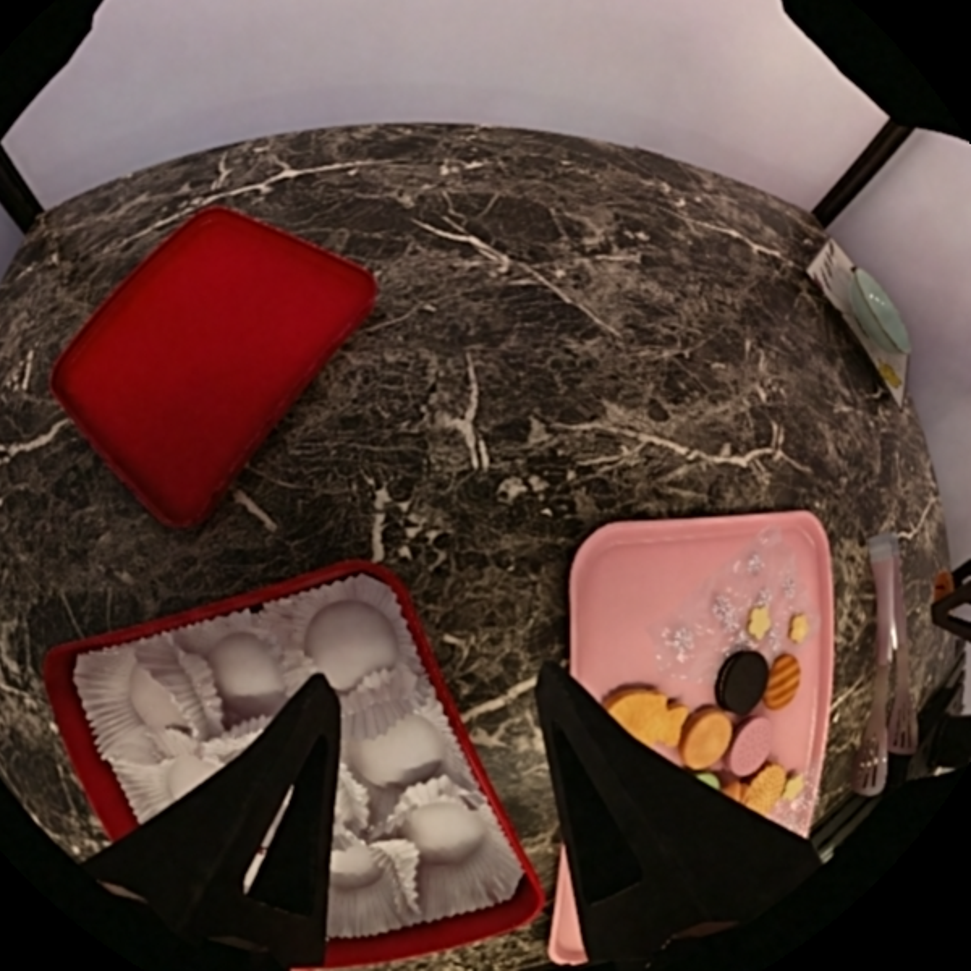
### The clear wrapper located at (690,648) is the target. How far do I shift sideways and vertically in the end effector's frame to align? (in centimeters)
Move 14.1 cm right and 8.4 cm down.

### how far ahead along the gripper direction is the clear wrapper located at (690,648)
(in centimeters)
That'd be 6.3 cm.

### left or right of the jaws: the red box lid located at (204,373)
Left!

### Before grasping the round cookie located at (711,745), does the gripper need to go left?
No.

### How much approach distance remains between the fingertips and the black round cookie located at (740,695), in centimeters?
Roughly 3.4 cm ahead of the tips.

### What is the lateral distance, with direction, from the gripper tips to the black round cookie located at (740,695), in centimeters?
17.5 cm right, roughly.

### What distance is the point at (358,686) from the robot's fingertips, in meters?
Looks like 0.101 m.

